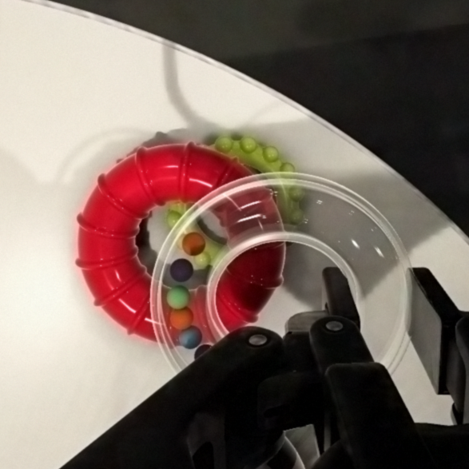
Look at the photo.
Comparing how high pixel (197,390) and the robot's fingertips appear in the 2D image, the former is lower.
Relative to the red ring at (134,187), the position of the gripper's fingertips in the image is lower.
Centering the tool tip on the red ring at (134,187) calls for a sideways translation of 92 mm left.
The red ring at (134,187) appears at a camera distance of 214 mm.
